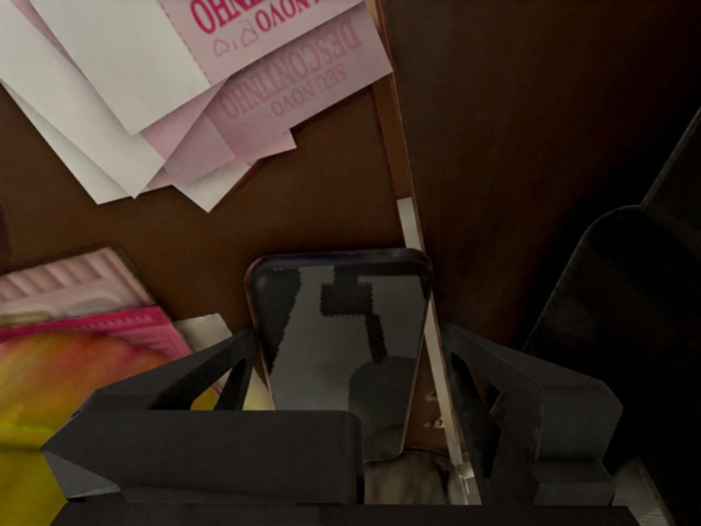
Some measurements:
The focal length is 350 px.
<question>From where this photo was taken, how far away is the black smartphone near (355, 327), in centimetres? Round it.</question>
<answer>15 cm.</answer>
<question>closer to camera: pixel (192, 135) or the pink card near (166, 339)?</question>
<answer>Pixel (192, 135).</answer>
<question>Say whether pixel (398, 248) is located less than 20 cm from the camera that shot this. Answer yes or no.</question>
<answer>Yes.</answer>
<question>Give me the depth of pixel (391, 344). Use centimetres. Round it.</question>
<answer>16 cm.</answer>
